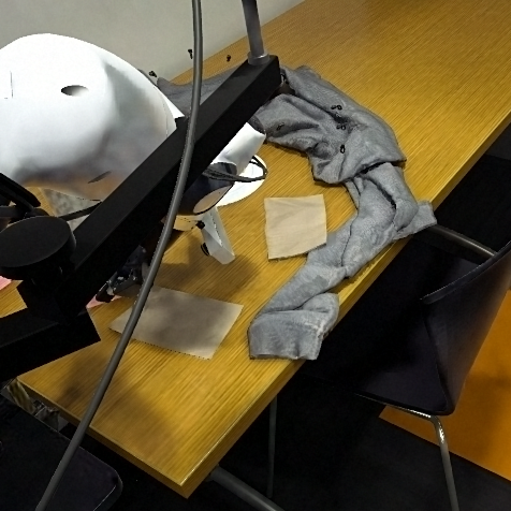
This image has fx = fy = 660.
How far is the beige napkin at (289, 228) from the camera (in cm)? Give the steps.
Physical size ≈ 10.0 cm
Edge pixels: (265, 230), (326, 226)
Size in pixels = sqrt((326 - 265)^2 + (230 - 226)^2) = 61 px
Depth = focal length * physical size / size in pixels = 660 * 10.0 / 61 = 108.2 cm
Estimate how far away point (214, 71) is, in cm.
155.7
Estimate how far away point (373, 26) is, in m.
1.686
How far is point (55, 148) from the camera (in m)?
0.407
